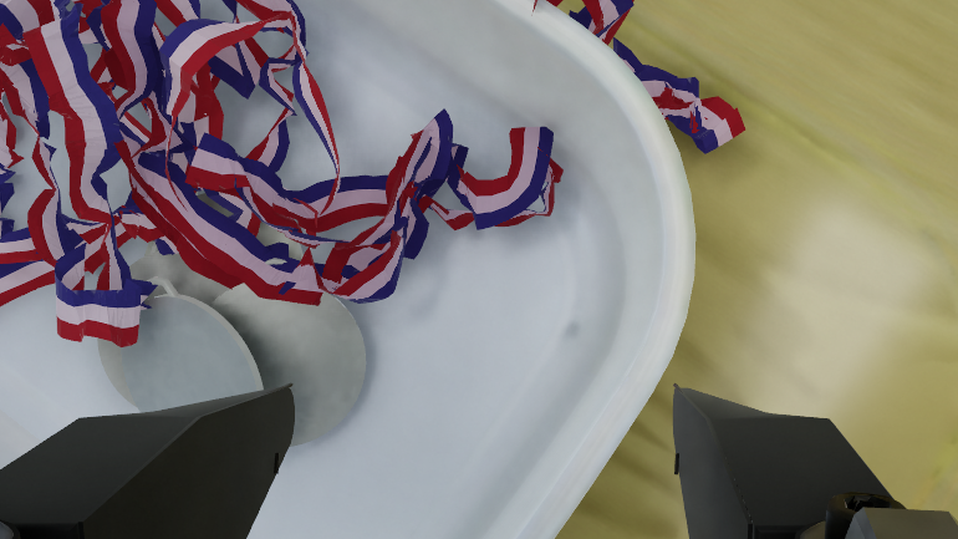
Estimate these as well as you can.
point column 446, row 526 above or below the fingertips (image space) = below
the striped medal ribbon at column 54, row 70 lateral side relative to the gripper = left
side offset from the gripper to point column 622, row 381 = 21 millimeters right
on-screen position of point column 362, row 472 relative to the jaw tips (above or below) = below
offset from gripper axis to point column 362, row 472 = 34 millimeters left; 46 millimeters down
